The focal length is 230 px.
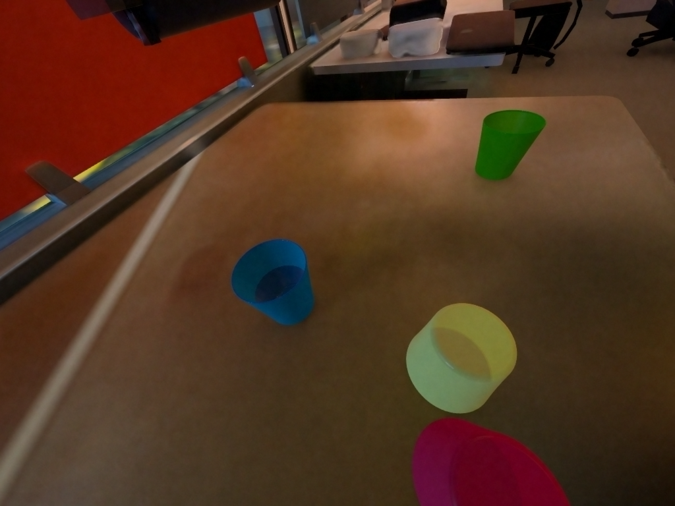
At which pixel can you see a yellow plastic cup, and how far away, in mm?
(461, 360), 160 mm

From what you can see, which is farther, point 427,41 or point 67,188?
point 427,41

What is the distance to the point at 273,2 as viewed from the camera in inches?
5.47

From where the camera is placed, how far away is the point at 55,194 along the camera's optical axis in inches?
17.21

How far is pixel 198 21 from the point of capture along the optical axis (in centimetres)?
11.3

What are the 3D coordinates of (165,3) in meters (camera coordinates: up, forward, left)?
(0.104, 0.097, 0.072)

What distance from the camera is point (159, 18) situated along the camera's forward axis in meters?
0.098

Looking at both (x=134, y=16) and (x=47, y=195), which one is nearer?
(x=134, y=16)

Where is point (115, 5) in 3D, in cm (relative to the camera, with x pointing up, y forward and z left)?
(9.4, 8.7, 8.4)

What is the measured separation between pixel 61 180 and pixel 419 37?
1.063m

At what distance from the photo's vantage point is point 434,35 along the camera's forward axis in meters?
0.779

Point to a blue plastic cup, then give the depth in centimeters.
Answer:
(276, 271), 28.5 centimeters

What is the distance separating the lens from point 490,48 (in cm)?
71.7

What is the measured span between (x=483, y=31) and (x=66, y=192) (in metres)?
1.305

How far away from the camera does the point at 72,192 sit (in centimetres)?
45.5

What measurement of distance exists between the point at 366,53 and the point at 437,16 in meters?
0.301

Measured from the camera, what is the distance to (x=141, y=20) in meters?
0.098

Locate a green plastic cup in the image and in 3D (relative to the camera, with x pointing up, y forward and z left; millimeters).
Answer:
[503, 146], at (157, 341, -244)

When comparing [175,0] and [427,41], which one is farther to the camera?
[427,41]

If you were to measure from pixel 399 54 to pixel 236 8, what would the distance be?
97.4cm
